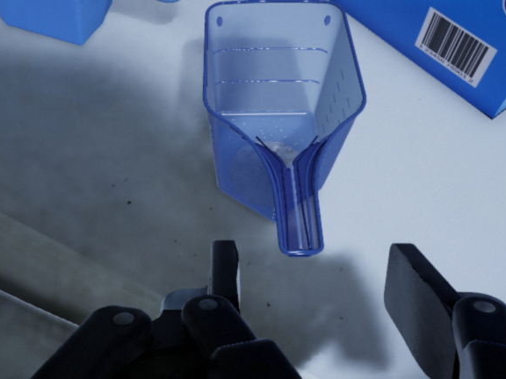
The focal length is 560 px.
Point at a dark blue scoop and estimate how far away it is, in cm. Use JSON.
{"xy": [249, 60], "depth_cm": 27.8}
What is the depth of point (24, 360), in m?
0.27
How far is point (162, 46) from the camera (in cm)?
33.0
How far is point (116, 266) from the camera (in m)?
0.26
